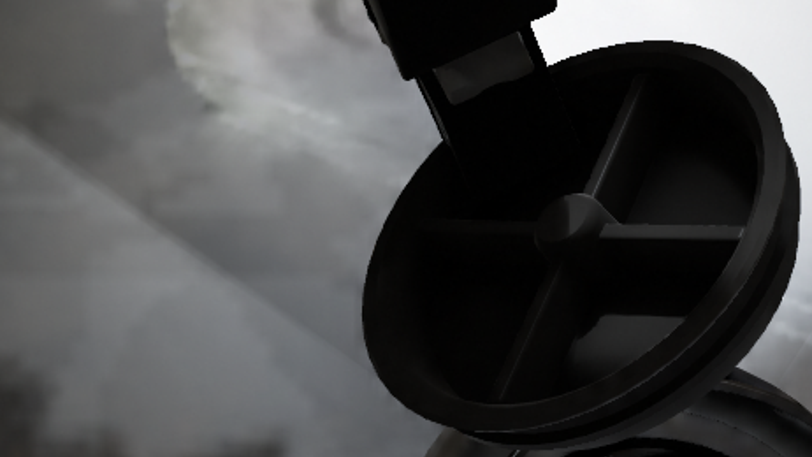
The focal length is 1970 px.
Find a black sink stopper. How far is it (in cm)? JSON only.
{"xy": [559, 331], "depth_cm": 33.0}
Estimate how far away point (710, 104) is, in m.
0.349
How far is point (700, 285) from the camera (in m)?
0.331
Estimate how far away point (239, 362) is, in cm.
40.5
